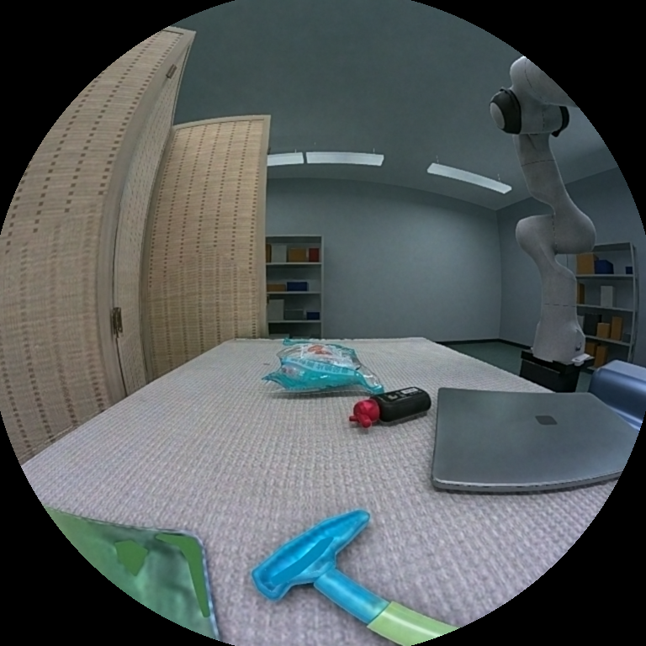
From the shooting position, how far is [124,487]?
105 mm

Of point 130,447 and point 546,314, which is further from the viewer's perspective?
point 546,314

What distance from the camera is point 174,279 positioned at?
72.4 cm

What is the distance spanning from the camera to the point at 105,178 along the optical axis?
0.757ft

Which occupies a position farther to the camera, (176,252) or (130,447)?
(176,252)

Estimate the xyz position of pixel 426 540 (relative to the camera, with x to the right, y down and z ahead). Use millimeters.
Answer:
(66, 140, 90)

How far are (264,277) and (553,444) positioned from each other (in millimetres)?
866

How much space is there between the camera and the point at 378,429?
0.794 ft

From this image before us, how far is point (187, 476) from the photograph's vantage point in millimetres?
145

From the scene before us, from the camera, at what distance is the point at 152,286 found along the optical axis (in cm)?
70.7

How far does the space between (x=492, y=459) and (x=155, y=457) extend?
1.028 ft

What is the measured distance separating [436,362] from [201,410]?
1.634 feet

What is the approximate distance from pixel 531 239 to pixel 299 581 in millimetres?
738

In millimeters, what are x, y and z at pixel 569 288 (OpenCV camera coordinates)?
(601, -85, 324)

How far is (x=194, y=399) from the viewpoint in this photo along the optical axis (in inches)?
11.68

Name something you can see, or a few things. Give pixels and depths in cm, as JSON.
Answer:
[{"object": "black bottle", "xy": [413, 405], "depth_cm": 25.2}, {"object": "gray laptop", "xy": [468, 434], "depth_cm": 18.4}]

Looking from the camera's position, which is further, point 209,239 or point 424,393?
point 209,239

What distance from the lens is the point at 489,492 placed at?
0.380 feet
